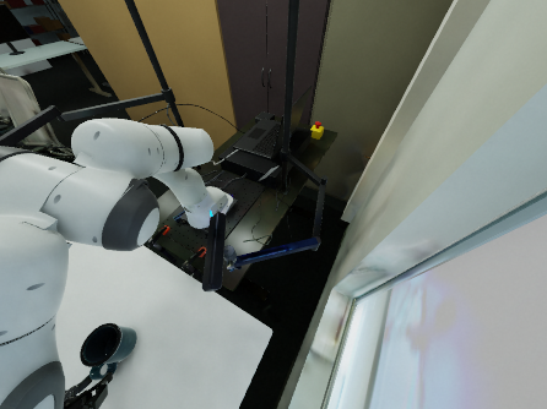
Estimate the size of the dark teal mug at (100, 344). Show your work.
Real size ≈ 12.3 cm
Endpoints: (88, 334), (120, 361)
Size in the image = √((120 - 88)² + (361 - 334)²) = 42 px
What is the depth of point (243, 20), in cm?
127.4
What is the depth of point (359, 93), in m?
1.24
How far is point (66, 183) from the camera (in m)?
0.24
